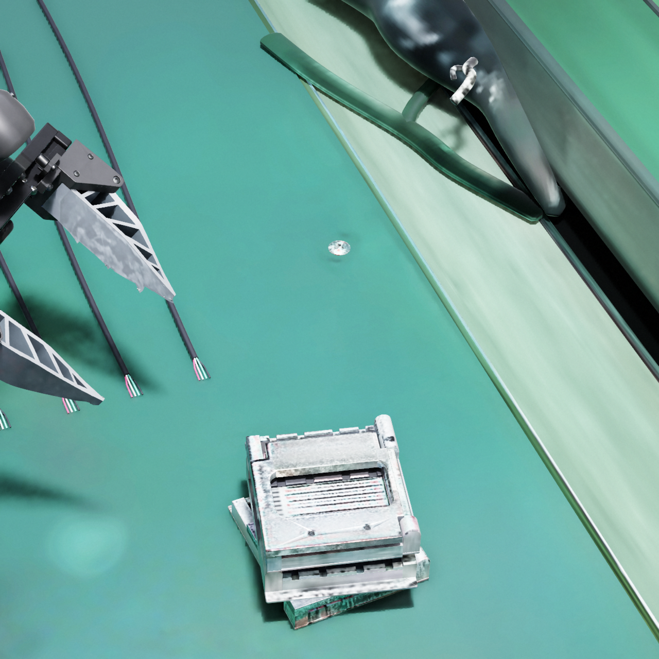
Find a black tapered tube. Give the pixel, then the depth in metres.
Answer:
(469, 61), 1.104 metres

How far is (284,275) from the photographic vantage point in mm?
1061

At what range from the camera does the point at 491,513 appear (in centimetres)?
92.6

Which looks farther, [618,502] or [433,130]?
[433,130]

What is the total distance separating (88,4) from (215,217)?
10.18 inches

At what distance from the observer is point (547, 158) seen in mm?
1103

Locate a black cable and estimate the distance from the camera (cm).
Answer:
[15, 291], 103.8 cm

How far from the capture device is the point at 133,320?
40.47 inches

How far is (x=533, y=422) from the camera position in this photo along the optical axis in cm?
97.8

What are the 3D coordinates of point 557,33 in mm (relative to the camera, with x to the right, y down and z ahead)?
(142, -184, 1104)

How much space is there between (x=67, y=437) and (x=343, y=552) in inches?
7.55

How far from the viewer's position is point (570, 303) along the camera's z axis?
1.051 metres

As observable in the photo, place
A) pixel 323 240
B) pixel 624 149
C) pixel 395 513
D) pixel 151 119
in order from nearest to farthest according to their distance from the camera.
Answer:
pixel 395 513, pixel 624 149, pixel 323 240, pixel 151 119

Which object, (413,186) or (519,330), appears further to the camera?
(413,186)

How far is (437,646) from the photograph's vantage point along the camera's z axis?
862 millimetres

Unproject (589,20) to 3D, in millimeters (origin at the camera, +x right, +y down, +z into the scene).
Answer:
(164, -195, 1116)

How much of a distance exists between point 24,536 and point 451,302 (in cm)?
29.5

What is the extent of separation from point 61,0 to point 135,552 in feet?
1.711

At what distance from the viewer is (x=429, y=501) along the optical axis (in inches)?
36.67
